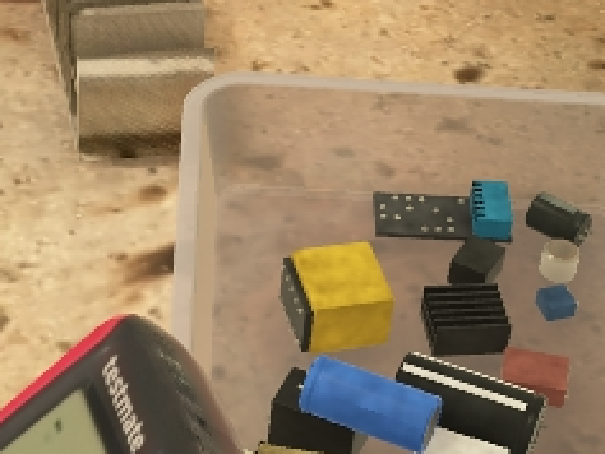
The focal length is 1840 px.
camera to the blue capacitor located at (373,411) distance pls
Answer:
50.9 cm
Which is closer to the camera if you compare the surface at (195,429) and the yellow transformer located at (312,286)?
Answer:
the surface at (195,429)
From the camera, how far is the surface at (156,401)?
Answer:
38.6 cm
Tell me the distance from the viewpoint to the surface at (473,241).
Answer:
60.1 cm
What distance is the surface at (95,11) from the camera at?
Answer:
62.2 cm
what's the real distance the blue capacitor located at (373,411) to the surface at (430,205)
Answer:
13.2 cm
